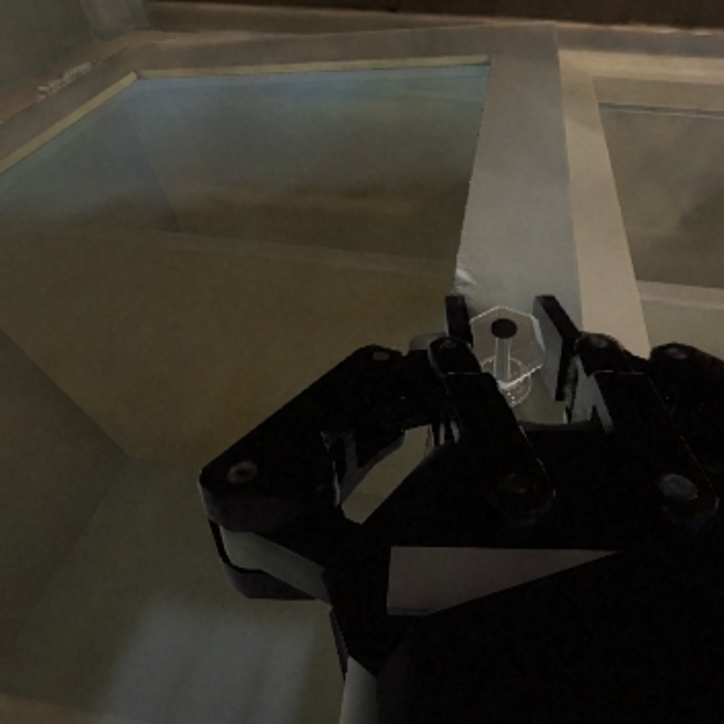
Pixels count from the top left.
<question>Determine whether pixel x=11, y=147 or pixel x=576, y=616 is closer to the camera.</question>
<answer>It's pixel x=576, y=616.</answer>
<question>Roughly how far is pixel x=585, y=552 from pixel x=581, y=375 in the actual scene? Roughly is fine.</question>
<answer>roughly 6 centimeters</answer>
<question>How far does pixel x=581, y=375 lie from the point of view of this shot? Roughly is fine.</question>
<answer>It's 11 centimeters away.</answer>
